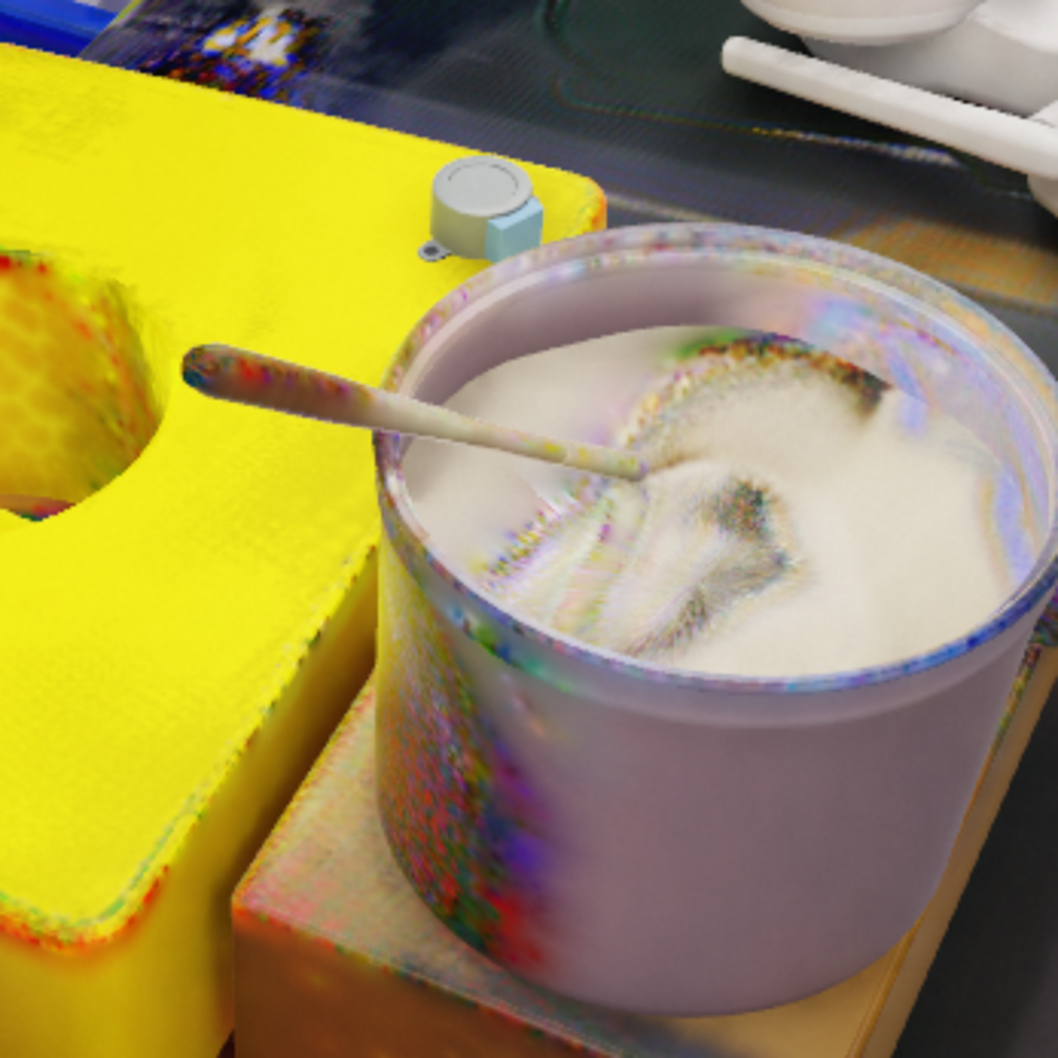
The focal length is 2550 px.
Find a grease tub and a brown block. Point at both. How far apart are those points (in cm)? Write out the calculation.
Grease tub: at (614, 745), depth ≈ 44.7 cm
Brown block: at (318, 916), depth ≈ 52.2 cm
Gap in the image plane ≈ 6.2 cm
Depth gap = 52.2 − 44.7 = 7.5 cm
Distance = √(gap in the image plane² + depth gap²) = √(6.2² + 7.5²) = 9.7 cm
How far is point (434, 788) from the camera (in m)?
0.494
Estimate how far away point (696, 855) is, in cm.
46.2
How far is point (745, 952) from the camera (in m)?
0.484
